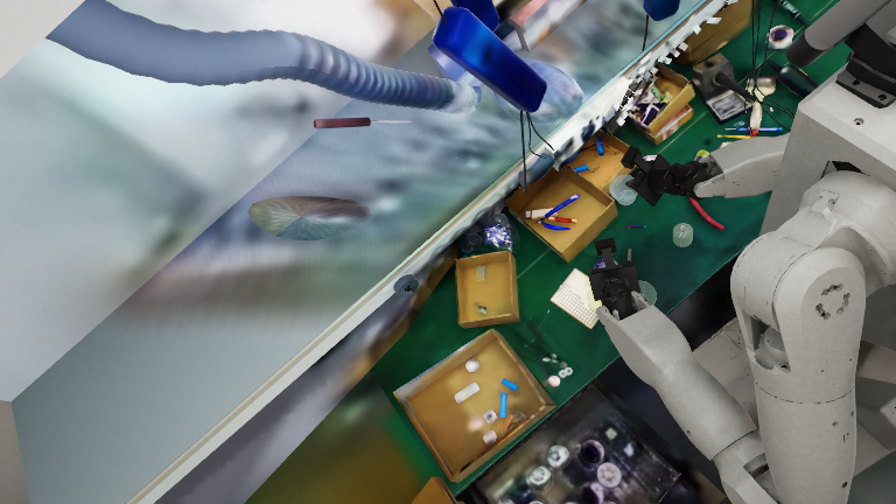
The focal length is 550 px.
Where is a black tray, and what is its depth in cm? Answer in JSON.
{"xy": [583, 418], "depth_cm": 171.3}
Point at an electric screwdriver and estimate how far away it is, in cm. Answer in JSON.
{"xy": [791, 77], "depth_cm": 138.7}
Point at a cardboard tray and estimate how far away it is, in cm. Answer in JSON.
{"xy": [440, 415], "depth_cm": 143.0}
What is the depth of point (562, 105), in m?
1.020
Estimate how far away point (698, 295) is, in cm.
208.6
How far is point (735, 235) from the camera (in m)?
1.333
